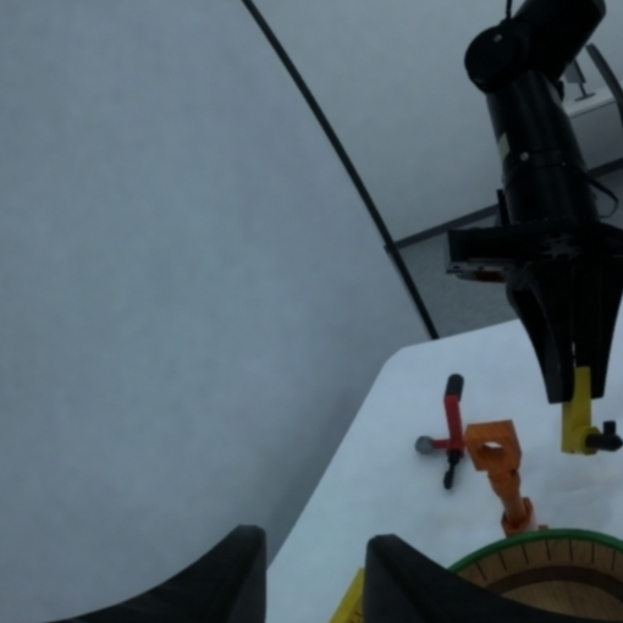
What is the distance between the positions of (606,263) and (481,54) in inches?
6.80

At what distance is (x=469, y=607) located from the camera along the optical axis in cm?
3.9

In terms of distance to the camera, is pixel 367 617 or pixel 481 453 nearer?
pixel 367 617

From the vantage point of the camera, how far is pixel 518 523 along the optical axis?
0.259 meters

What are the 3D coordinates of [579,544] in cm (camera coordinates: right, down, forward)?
(18.5, 16.3, 19.7)

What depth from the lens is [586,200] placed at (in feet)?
0.576

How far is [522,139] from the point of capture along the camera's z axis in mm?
200

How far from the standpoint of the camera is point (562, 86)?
22.3cm

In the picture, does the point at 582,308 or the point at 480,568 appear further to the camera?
the point at 480,568

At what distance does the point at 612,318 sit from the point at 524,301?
54mm

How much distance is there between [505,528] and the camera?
260mm

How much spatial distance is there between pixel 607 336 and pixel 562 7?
0.222 metres

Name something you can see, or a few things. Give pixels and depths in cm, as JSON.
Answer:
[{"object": "green-rimmed curved panel", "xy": [494, 560], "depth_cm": 23.1}, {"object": "orange rod", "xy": [494, 458], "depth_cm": 23.6}, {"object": "red crank handle", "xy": [452, 446], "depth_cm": 45.8}]

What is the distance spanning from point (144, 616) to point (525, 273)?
20.5 cm

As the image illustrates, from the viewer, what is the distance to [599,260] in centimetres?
16.5

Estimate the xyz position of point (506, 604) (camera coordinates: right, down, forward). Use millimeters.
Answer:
(25, 38, 37)

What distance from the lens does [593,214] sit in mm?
174

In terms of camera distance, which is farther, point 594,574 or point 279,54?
point 279,54
